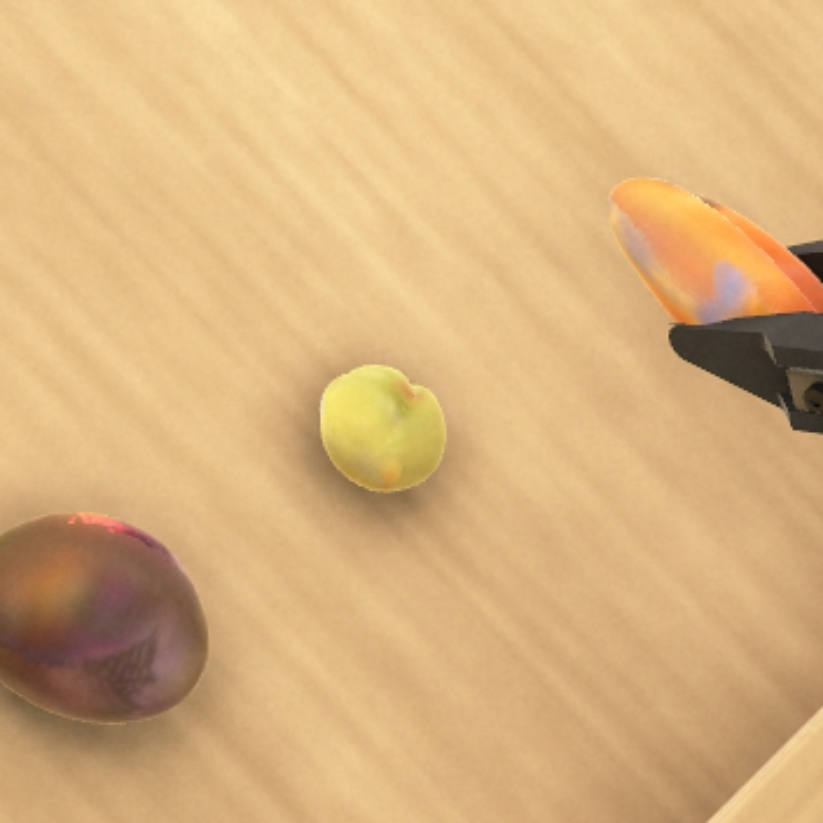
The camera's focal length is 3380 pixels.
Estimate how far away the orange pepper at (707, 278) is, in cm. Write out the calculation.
Physical size ≈ 2.6 cm
Opposite edges: (675, 322), (750, 222)
Apparent size = √((750 - 675)² + (322 - 222)²) = 125 px
Distance = focal length × physical size / apparent size = 3380 × 2.6 / 125 = 70.3 cm
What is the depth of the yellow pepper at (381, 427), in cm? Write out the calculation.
Physical size ≈ 2.7 cm
Opposite edges: (320, 427), (445, 427)
Apparent size = 445 - 320 = 125 px
Distance = focal length × physical size / apparent size = 3380 × 2.7 / 125 = 73.0 cm
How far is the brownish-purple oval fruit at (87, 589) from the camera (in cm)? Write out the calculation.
Physical size ≈ 4.1 cm
Opposite edges: (87, 512), (87, 721)
Apparent size = 721 - 512 = 209 px
Distance = focal length × physical size / apparent size = 3380 × 4.1 / 209 = 66.3 cm
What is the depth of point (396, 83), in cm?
76.7
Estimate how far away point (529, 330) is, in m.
0.749
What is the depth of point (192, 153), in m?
0.743
